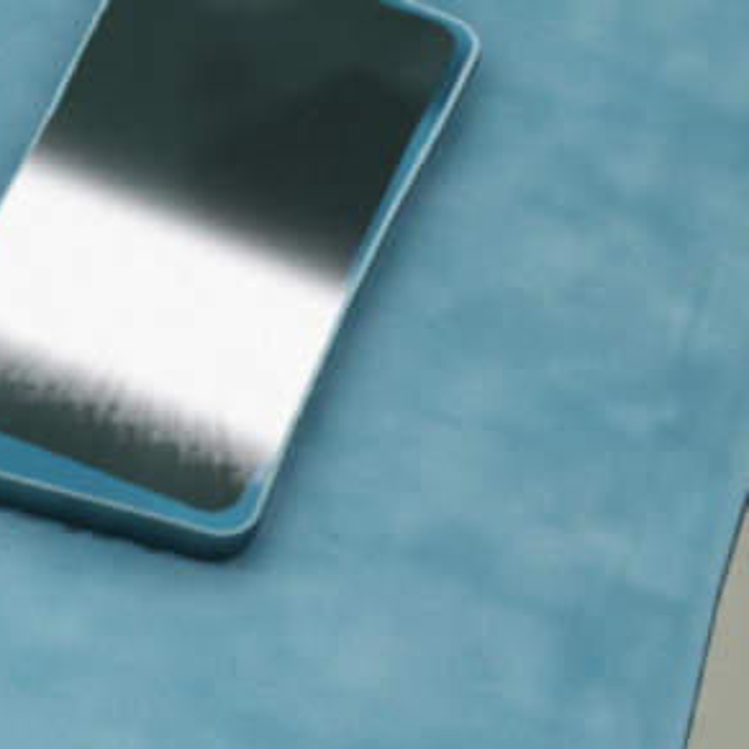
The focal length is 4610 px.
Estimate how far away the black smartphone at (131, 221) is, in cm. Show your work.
Physical size: about 7.9 cm
Edge pixels: (15, 167), (346, 323)
Size in pixels = sqrt((346 - 15)^2 + (323 - 167)^2) = 366 px
Distance = focal length * physical size / size in pixels = 4610 * 7.9 / 366 = 99.5 cm
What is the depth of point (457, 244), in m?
1.001
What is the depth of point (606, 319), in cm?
99.3
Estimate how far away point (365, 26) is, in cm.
102.8
